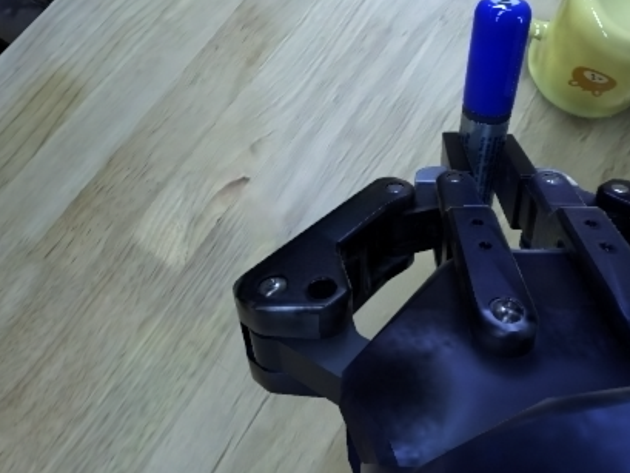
Comparing the spot at pixel (62, 94) and the spot at pixel (482, 134), the more distant object is the spot at pixel (62, 94).
Measured from the camera, the spot at pixel (193, 151) is 34.6 centimeters away.
The depth of the spot at pixel (153, 352) is 33.5 centimeters.
